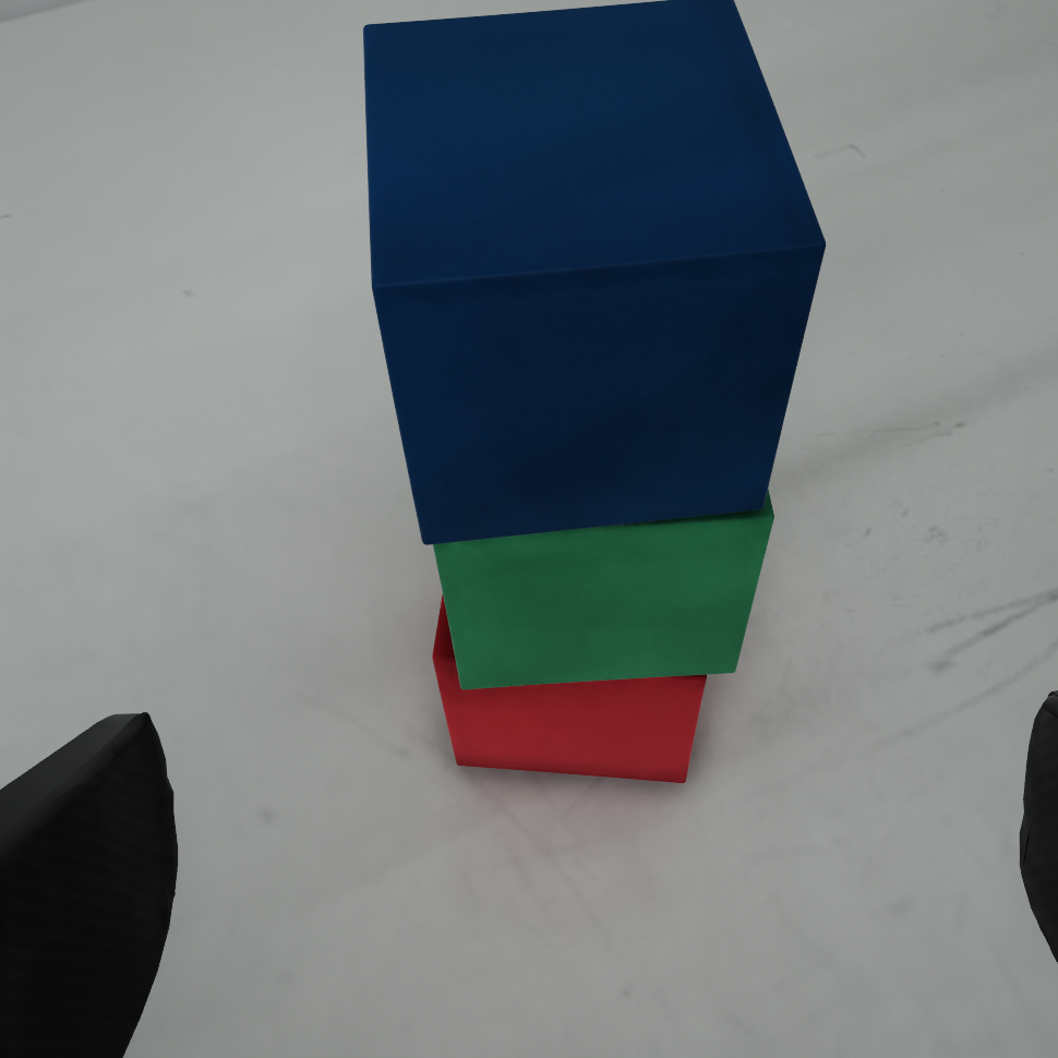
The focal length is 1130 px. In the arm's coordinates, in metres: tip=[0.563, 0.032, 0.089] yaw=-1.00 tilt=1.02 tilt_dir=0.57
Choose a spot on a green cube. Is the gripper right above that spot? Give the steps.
Green cube: at (686, 596)
Spot straight below the gripper: (584, 1026)
Error right in the image ≈ 0.016 m
Error up in the image ≈ 0.048 m
Image right, in the arm's axes = (cos(yaw), sin(yaw)) = (cos(-1.00), sin(-1.00)) = (0.540, -0.841)
Image up, in the arm's axes = (-sin(yaw), cos(yaw)) = (0.841, 0.540)
Move = error right * image right + error up * image up = 0.016 * (0.540, -0.841) + 0.048 * (0.841, 0.540) = (0.049, 0.012) m
New position = tip + move = (0.563, 0.032) + (0.049, 0.012) = (0.612, 0.044) m
Length of the move = sqrt(0.049^2 + 0.012^2) = 0.050 m
Lined up (within 0.02 m)? 0.050 >= 0.02, so no
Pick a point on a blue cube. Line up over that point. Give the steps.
Blue cube: at (579, 166)
Spot straight below the gripper: (584, 1026)
Error right in the image ≈ -0.001 m
Error up in the image ≈ 0.064 m
Image right, in the arm's axes = (cos(yaw), sin(yaw)) = (cos(-1.00), sin(-1.00)) = (0.540, -0.841)
Image up, in the arm's axes = (-sin(yaw), cos(yaw)) = (0.841, 0.540)
Move = error right * image right + error up * image up = -0.001 * (0.540, -0.841) + 0.064 * (0.841, 0.540) = (0.053, 0.035) m
New position = tip + move = (0.563, 0.032) + (0.053, 0.035) = (0.616, 0.067) m
Length of the move = sqrt(0.053^2 + 0.035^2) = 0.064 m
Lined up before moving (within 0.02 m)? 0.064 >= 0.02, so no
